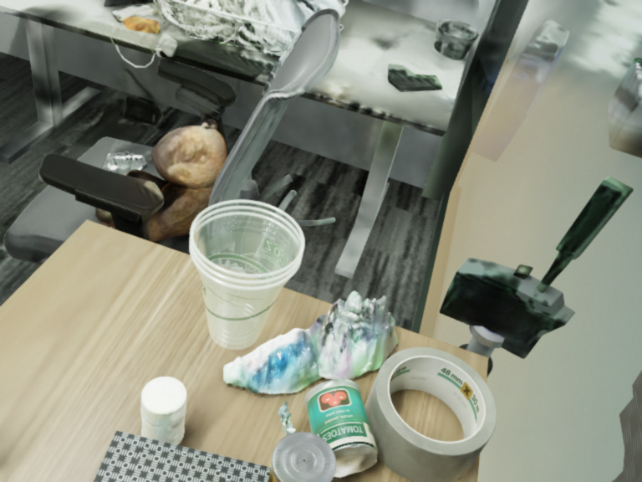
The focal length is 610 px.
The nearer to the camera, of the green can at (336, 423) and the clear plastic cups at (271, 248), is the green can.
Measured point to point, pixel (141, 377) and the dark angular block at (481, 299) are 32 centimeters apart.
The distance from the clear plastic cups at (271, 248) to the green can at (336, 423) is 17 centimeters.
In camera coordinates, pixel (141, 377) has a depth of 53 centimeters.
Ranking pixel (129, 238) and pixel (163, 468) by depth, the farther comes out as pixel (129, 238).
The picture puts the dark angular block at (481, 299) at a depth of 58 centimeters.
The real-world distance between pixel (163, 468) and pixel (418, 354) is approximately 24 centimeters.
